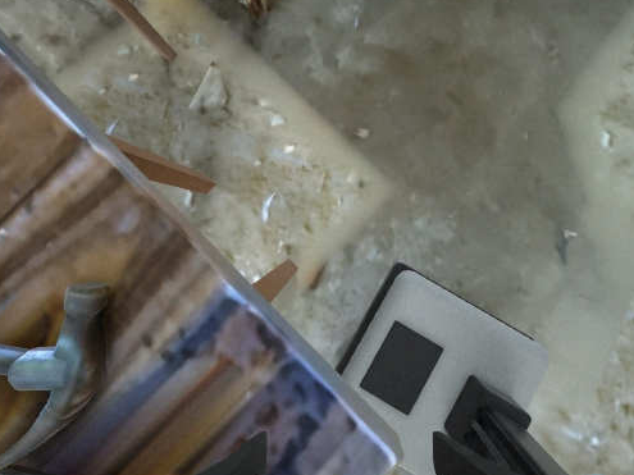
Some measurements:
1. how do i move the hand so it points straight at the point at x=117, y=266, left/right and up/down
Shift 18.5 centimetres to the left and 5.9 centimetres up.
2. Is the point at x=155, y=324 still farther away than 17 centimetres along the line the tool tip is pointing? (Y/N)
N
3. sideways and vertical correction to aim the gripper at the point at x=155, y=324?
Approximately 15.2 centimetres to the left and 1.2 centimetres up.
